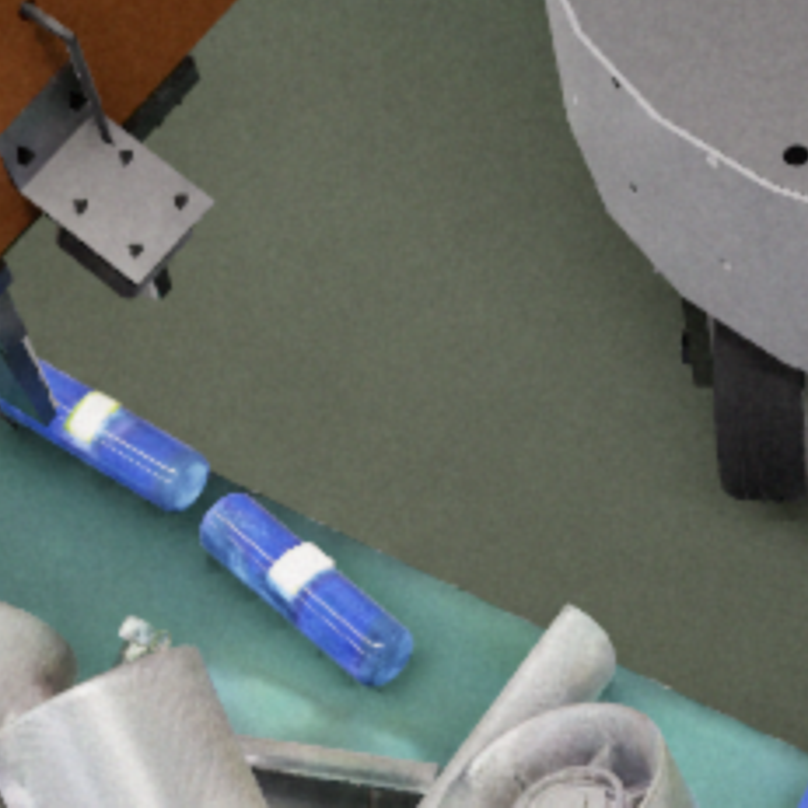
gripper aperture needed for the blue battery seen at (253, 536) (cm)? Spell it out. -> Two centimetres
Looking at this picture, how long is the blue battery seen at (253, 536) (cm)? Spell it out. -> Six centimetres
